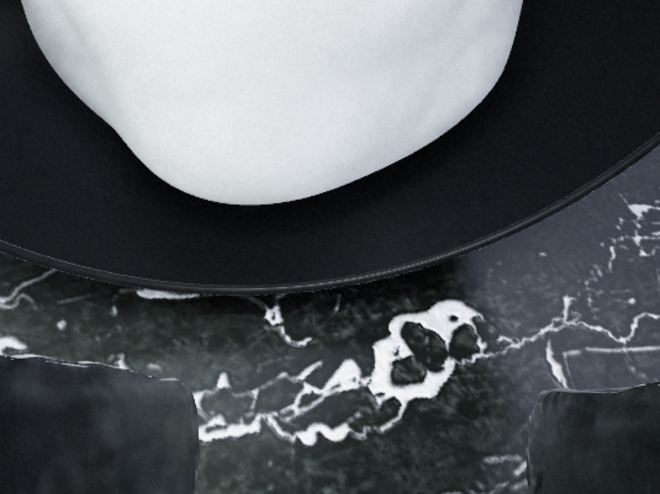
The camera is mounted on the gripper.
What is the depth value of the surface at column 631, row 57?
A. 120 mm
B. 230 mm
C. 442 mm
=> B.
Estimate the camera's range to the surface at column 180, row 365.
A. 231 mm
B. 130 mm
C. 410 mm
D. 727 mm
=> A.
Compute the depth of the surface at column 15, row 447 in camera coordinates.
A. 51 mm
B. 23 mm
C. 111 mm
=> A.
From where this photo was taken, how far away is the surface at column 510, row 95?
A. 401 mm
B. 632 mm
C. 254 mm
=> C.
Could you estimate how far the surface at column 628, row 292 is from the camera?
A. 71 mm
B. 111 mm
C. 173 mm
D. 270 mm
=> D.
Checking: how far is the surface at column 144, row 330 from my camera right now?
A. 410 mm
B. 236 mm
=> B.
